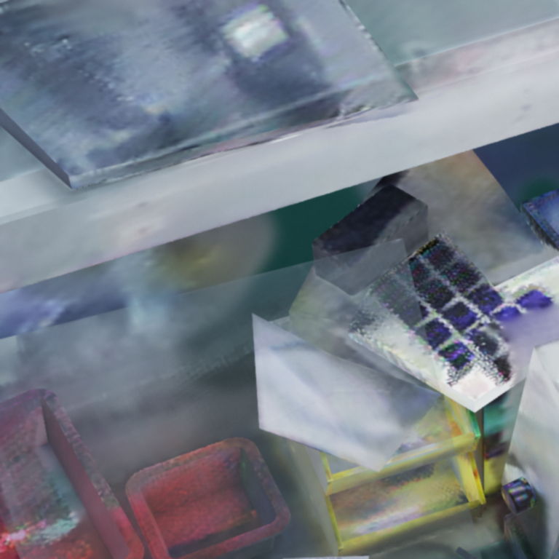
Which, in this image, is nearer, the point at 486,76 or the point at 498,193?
the point at 486,76

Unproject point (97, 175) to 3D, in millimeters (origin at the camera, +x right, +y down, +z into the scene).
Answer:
(-109, -62, 980)

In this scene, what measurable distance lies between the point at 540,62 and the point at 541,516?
365mm

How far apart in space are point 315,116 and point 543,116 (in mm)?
164

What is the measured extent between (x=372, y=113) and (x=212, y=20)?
12.4 centimetres

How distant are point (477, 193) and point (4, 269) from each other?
52.9cm

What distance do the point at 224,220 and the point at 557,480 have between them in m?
0.318

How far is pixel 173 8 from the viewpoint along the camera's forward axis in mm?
1056

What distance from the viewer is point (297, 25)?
1044mm

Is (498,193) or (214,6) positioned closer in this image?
(214,6)

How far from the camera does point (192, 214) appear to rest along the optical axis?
1018mm

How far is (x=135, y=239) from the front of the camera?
1015 millimetres

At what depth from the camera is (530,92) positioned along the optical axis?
1.050 m

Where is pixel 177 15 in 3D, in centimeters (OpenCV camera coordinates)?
(-6.6, -17.1, 105.2)

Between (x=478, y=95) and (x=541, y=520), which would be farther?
(x=541, y=520)

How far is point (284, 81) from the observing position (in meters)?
1.020

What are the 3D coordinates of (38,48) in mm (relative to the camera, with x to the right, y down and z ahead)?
(-155, -149, 1048)

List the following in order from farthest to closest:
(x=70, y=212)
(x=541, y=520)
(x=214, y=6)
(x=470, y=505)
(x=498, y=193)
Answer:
1. (x=498, y=193)
2. (x=470, y=505)
3. (x=541, y=520)
4. (x=214, y=6)
5. (x=70, y=212)

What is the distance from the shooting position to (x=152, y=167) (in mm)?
988

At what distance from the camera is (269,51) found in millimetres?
1034

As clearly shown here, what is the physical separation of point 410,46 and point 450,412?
0.370m

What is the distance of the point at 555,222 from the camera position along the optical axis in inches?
55.68

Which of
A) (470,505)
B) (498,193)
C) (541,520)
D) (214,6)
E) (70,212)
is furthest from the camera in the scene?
(498,193)
